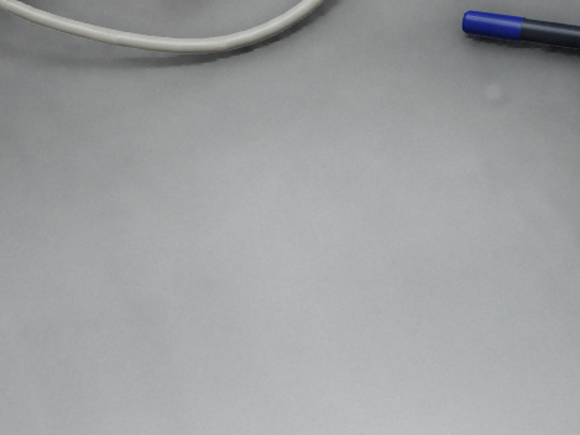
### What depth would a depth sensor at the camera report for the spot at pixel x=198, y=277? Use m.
0.429 m

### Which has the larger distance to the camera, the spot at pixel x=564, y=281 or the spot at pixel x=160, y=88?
the spot at pixel x=160, y=88

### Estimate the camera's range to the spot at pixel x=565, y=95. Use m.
0.463 m

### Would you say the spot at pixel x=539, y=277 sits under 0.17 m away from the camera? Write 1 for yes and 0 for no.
0

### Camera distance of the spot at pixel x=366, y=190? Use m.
0.445 m

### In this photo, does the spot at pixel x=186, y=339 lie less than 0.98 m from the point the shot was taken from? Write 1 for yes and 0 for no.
1

